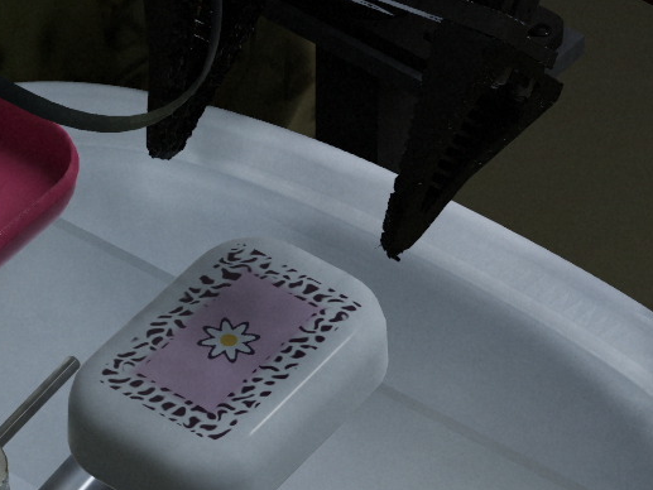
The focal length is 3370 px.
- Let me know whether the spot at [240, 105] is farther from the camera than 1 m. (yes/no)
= yes
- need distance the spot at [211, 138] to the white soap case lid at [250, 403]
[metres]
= 0.50
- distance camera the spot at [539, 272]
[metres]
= 1.57
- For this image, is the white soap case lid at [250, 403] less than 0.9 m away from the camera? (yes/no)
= no
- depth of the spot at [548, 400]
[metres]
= 1.57
